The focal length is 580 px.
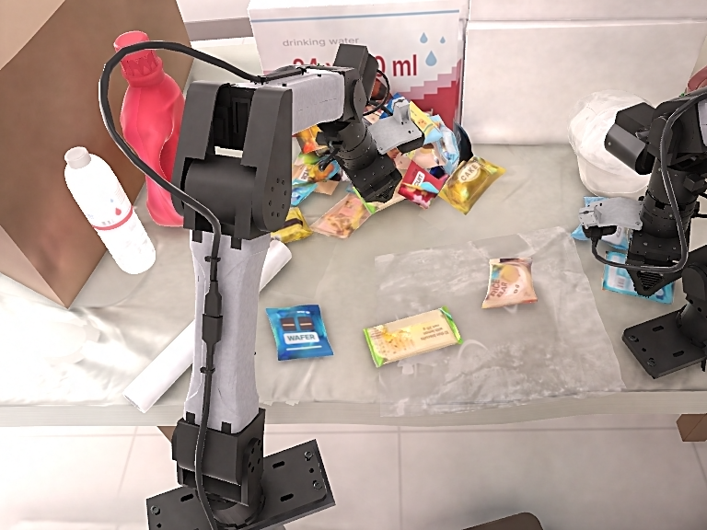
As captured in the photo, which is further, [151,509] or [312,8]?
[312,8]

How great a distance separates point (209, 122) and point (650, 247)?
0.552 meters

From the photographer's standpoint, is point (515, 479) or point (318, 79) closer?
point (318, 79)

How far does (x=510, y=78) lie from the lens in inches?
37.24

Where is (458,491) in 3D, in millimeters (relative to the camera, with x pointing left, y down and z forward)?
(-213, 459, 1181)

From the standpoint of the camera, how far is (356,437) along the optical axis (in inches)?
50.15

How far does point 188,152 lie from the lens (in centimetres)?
51.3

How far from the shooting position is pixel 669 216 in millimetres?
711

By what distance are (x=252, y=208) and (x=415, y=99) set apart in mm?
607

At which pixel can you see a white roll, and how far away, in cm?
[163,365], 77.2 cm

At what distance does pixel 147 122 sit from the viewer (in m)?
0.829

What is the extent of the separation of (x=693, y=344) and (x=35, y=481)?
51.38 inches

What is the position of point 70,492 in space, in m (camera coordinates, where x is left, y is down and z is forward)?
(0.609, 0.490, 1.257)

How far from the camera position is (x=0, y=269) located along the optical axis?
942mm

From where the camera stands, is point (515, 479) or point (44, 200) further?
point (515, 479)

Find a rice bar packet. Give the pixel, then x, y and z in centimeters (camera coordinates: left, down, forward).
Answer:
(515, 286), at (-22.3, 3.0, 80.7)

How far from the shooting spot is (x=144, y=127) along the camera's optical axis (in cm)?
82.8

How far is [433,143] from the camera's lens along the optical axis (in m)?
0.978

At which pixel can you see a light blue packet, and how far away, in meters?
(445,145), 0.950 meters

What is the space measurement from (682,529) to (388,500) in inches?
21.88

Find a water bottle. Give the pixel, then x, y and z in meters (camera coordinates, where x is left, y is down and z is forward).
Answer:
[86, 184], at (0.357, -0.107, 0.779)
